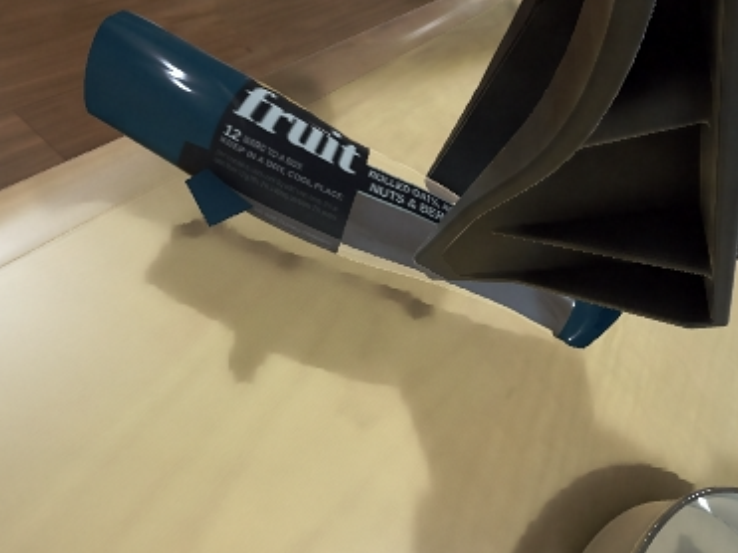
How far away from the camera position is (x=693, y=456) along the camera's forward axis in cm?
23.8

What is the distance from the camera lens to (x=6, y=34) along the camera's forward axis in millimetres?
1026

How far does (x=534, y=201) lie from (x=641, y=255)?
0.025m

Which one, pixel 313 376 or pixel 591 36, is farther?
pixel 313 376

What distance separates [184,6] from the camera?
1.209m

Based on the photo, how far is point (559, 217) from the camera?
106 millimetres

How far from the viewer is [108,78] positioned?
0.125m

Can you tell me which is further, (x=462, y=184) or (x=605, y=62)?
(x=462, y=184)

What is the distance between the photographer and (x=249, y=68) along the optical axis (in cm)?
121.6

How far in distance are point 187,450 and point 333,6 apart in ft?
4.891

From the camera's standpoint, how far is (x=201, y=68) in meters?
0.128

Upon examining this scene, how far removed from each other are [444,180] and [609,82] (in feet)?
0.312

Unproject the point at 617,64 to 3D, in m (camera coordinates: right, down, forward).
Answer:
(0.029, -0.025, 0.054)

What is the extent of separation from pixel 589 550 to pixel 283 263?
0.165 metres

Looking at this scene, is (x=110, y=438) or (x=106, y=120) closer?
(x=106, y=120)

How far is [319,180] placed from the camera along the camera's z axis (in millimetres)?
132

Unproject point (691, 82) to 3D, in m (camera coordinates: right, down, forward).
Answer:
(0.043, -0.026, 0.059)
